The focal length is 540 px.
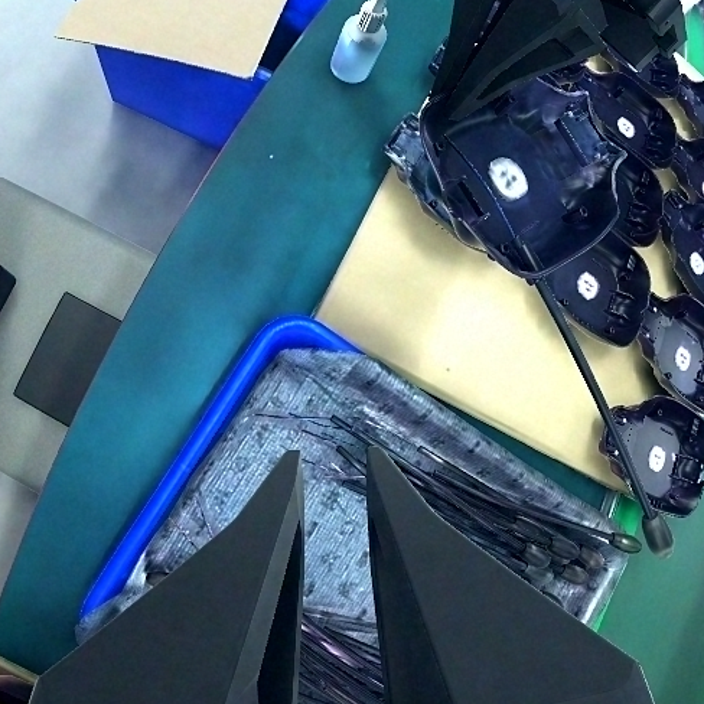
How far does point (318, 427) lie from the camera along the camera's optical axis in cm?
35.2

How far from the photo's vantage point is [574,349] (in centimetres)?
22.9

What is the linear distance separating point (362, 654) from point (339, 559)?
7.1 centimetres

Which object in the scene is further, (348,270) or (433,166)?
(348,270)

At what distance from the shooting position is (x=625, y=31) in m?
0.18

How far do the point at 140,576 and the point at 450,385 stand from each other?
0.25 metres

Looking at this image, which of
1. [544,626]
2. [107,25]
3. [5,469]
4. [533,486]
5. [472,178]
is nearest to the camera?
[544,626]

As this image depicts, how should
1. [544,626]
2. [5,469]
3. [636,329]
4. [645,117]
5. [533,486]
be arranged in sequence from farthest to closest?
[5,469] > [645,117] > [636,329] > [533,486] > [544,626]

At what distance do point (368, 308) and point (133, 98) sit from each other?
0.97 meters

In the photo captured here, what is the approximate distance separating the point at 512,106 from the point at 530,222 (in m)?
0.06

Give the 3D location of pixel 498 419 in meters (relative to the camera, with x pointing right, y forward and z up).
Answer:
(0.108, 0.387, -0.049)

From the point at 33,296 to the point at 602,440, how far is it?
0.87 m

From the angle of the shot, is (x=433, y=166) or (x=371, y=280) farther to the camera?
(x=371, y=280)

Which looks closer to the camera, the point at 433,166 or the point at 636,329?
the point at 433,166

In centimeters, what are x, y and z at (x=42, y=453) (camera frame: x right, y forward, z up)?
(-51.0, 78.4, -17.1)

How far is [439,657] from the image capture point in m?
0.05

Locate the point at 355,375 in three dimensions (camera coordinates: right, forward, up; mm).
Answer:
(2, 341, -15)

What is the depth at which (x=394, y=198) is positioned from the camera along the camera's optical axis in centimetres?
38.8

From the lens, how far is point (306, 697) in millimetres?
315

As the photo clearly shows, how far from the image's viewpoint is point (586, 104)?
0.831 ft

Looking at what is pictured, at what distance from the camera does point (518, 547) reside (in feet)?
1.18

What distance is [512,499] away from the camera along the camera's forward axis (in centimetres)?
37.5

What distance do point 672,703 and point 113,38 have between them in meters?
1.19
